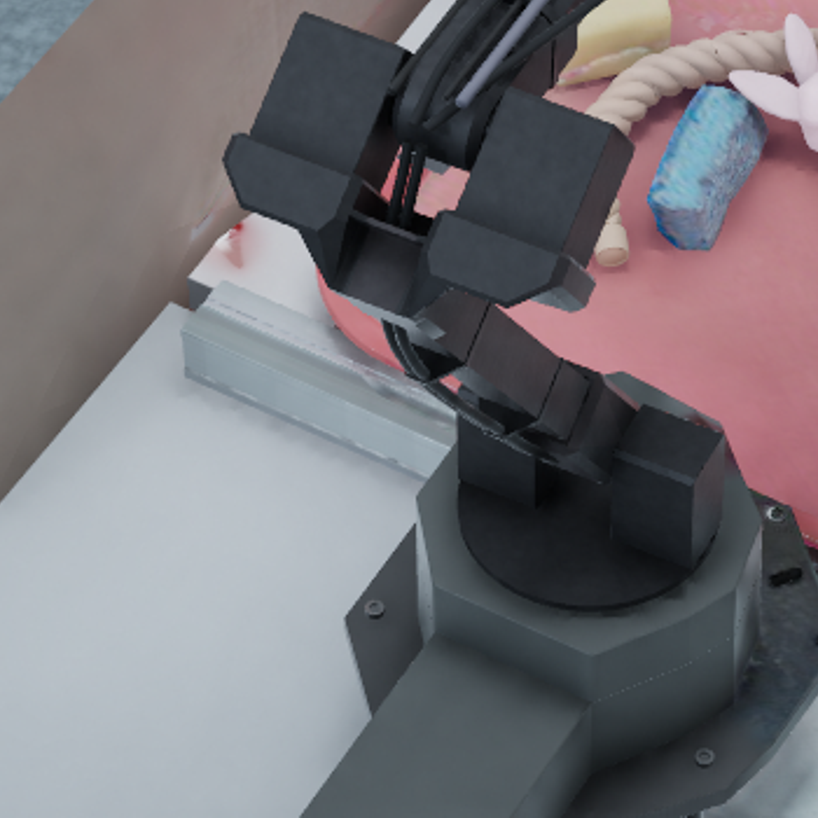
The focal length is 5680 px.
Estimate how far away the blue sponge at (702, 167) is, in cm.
216.4
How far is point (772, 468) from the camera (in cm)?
202.3
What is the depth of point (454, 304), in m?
1.64
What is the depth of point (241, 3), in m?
2.08
